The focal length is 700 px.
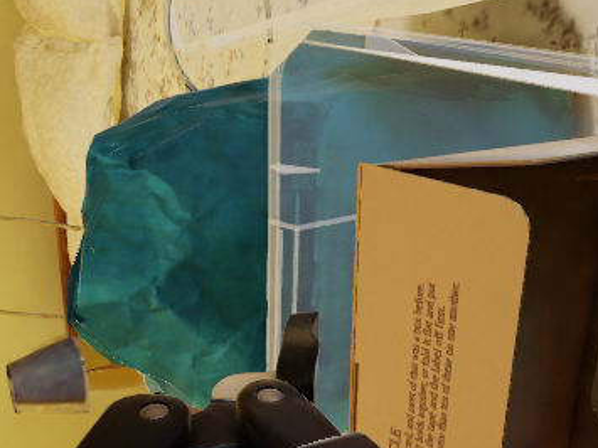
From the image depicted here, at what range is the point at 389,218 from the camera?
348mm

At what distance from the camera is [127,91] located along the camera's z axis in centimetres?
154.0

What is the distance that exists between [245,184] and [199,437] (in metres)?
0.363

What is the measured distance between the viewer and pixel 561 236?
1.514 feet

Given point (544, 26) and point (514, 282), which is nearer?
point (514, 282)

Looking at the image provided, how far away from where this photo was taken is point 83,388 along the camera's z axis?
76.55 inches

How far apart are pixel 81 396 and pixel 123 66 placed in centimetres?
93.9

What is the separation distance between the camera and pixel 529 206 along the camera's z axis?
0.434m

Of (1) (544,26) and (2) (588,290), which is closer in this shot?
(2) (588,290)

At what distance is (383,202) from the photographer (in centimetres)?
34.9

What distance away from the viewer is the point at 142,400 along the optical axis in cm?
11.6

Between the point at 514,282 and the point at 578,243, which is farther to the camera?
the point at 578,243

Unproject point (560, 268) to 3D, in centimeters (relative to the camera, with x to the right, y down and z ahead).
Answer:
(18.0, 3.1, 47.0)

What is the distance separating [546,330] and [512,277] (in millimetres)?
200

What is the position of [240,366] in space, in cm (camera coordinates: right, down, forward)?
(-4.5, 11.0, 53.2)

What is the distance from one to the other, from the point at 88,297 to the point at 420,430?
250 millimetres

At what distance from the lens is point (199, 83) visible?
3.970 feet
